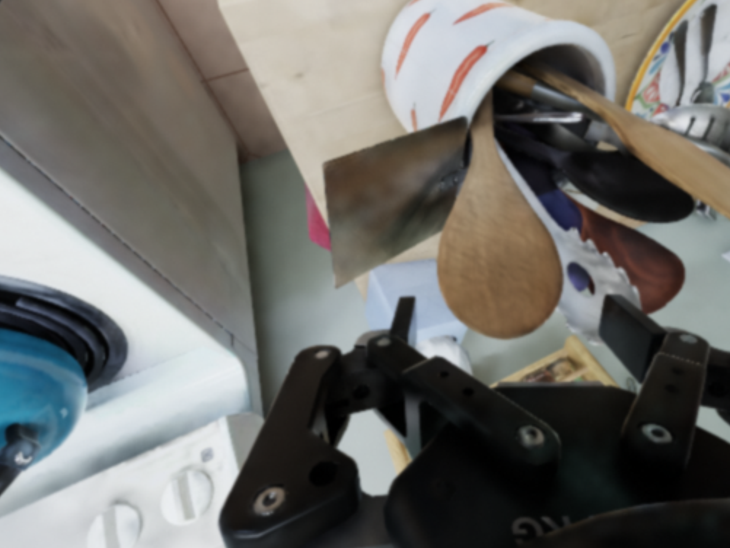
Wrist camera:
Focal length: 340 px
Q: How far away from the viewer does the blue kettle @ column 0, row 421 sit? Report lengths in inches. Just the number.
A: 15.7
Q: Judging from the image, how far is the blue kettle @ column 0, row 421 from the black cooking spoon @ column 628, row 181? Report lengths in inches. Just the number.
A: 23.3
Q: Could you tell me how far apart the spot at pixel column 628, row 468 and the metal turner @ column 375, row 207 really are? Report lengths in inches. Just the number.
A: 6.2
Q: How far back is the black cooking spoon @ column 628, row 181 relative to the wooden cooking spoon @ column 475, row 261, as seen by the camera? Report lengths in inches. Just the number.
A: 2.3
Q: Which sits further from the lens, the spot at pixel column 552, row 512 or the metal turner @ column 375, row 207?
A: metal turner @ column 375, row 207
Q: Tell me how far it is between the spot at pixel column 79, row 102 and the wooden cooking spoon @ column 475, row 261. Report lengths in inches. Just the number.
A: 21.5
